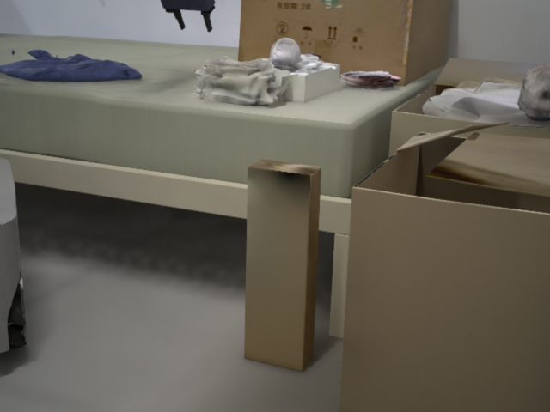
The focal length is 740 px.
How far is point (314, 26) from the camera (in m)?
2.179
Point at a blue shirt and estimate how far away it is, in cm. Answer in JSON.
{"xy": [58, 73], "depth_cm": 192.2}
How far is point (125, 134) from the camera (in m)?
1.809
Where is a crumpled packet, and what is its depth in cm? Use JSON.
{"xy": [375, 83], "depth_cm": 201.9}
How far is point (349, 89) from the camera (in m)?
2.042
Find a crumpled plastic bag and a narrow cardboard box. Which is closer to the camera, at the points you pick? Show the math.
Crumpled plastic bag: at (263, 85), depth ≈ 169.8 cm
Narrow cardboard box: at (287, 300), depth ≈ 150.3 cm
Compare the depths: 150.3 < 169.8
Closer: narrow cardboard box
